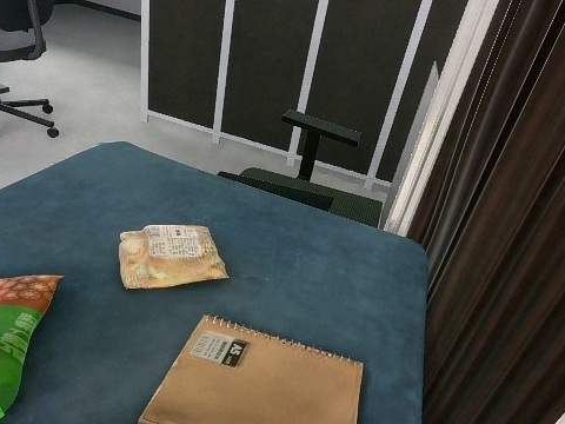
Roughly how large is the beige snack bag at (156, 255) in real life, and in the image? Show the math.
Physical span ≈ 12.9 cm
Opposite edges: (120, 259), (217, 251)
Apparent span = sqrt((217 - 120)^2 + (259 - 251)^2) = 97 px
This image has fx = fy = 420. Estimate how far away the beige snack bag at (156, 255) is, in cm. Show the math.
Depth = focal length * physical span / apparent span = 420 * 12.9 / 97 = 55.9 cm
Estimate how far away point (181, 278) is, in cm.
56.8
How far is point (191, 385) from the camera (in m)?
0.441
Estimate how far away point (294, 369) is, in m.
0.484
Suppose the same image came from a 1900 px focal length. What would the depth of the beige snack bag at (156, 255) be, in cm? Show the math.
Depth = focal length * physical span / apparent span = 1900 * 12.9 / 97 = 252.7 cm
